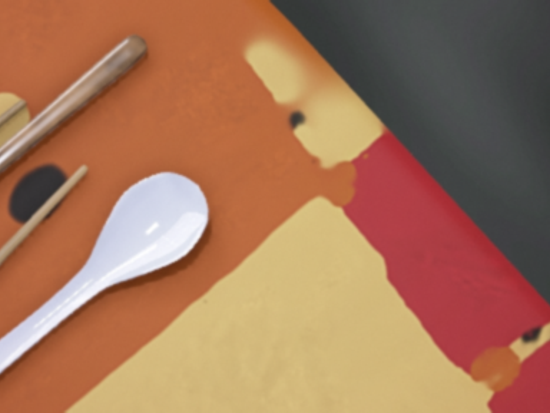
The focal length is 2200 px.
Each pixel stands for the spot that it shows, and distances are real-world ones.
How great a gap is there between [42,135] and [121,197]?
5.0 cm

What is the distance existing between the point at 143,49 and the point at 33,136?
2.75 inches

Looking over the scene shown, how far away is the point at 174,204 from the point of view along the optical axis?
3.476 feet

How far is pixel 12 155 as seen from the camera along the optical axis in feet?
3.47

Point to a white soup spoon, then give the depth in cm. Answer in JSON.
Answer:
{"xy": [163, 201], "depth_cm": 106.0}

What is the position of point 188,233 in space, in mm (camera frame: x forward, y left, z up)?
(1053, 42, -13)

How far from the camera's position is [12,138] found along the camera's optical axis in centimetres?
106.1

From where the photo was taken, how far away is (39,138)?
1.06 metres

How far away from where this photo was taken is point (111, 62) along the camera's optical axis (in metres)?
1.07

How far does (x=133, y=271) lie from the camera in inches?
41.30

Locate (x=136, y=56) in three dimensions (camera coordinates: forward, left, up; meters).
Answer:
(1.076, 0.068, 0.073)

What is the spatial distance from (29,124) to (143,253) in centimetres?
8.4

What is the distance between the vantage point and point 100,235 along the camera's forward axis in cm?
105.2

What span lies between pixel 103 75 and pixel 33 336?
0.13 meters

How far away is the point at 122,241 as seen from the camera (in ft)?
3.46

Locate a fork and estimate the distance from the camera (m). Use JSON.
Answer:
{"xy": [132, 53], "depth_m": 1.076}
